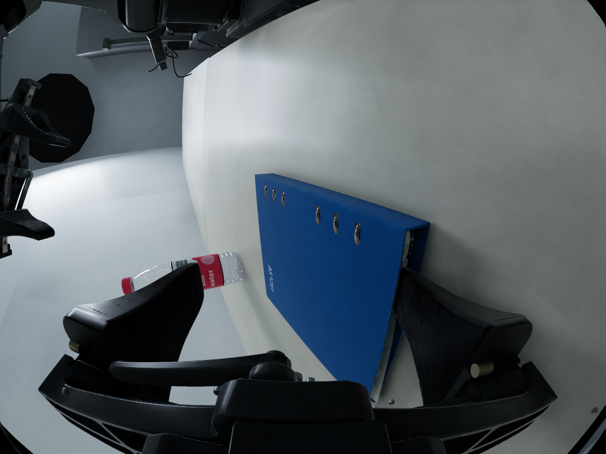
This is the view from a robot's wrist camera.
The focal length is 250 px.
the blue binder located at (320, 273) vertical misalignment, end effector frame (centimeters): 2.3 down
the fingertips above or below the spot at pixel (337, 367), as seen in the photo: above
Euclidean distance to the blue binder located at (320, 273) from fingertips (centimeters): 5.5
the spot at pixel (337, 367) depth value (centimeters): 18.2
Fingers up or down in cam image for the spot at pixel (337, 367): down
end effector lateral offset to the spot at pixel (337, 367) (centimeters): 3.0 right
